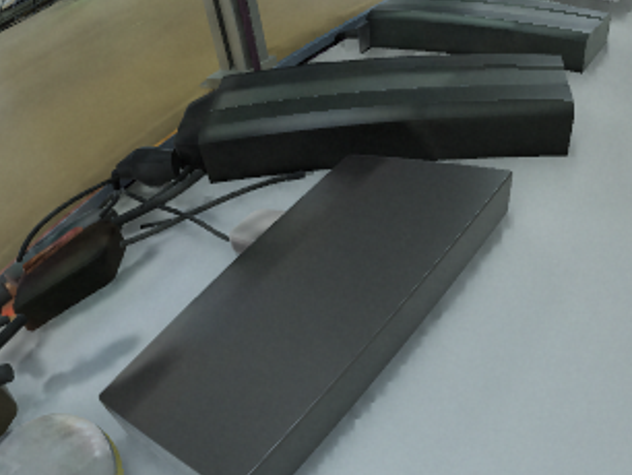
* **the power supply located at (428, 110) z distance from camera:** 37 centimeters
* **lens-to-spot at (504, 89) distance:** 39 centimeters
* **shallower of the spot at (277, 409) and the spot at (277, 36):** the spot at (277, 409)
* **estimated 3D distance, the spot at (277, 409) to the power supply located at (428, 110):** 26 centimeters
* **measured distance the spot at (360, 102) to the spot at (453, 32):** 23 centimeters
